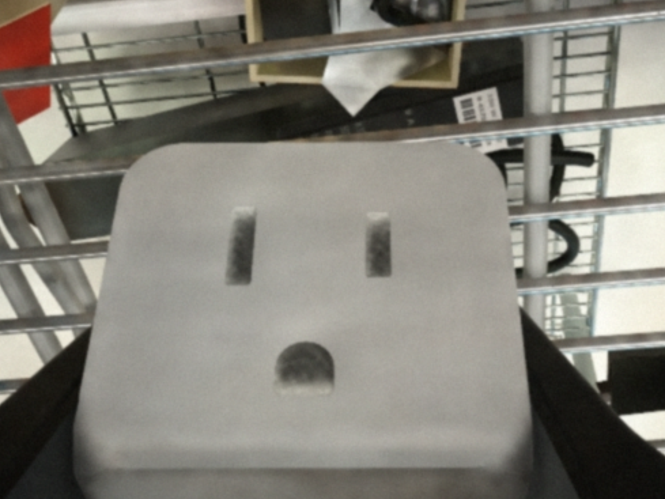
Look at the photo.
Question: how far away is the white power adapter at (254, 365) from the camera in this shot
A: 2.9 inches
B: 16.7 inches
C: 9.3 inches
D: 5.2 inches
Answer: A

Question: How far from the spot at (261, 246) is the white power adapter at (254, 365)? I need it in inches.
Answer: 0.5 inches

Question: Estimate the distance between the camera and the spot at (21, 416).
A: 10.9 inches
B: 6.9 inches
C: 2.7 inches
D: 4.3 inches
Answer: C

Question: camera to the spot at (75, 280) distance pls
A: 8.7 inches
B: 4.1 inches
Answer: A

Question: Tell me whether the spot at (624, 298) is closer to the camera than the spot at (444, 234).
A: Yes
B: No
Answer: B

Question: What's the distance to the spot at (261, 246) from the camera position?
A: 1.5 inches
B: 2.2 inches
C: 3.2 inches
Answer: C

